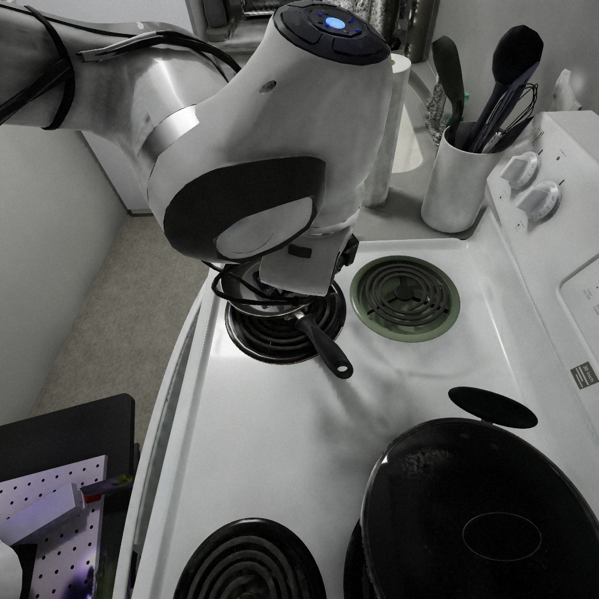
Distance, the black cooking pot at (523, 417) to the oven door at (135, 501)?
Approx. 56.6 cm

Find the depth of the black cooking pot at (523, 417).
Approx. 39.4 cm

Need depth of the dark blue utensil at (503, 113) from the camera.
Approx. 53.2 cm

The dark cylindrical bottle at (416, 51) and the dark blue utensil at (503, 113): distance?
Approx. 94.5 cm

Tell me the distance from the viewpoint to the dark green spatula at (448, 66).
Approx. 60.9 cm

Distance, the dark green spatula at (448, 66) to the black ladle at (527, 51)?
Approx. 12.7 cm

